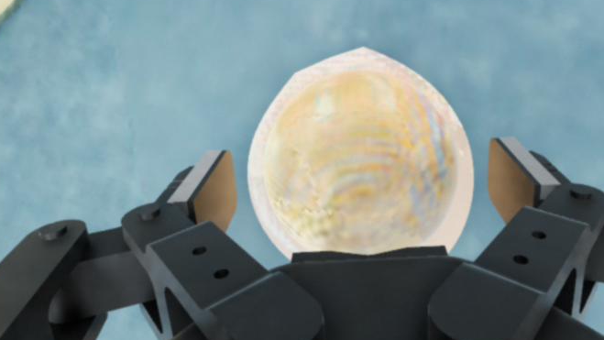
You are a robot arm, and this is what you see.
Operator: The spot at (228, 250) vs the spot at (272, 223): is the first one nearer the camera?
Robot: yes
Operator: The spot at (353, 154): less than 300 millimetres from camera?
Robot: yes
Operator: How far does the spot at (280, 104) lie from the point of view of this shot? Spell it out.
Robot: one hundred eighty-eight millimetres
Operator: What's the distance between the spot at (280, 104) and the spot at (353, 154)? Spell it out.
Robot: seventy millimetres
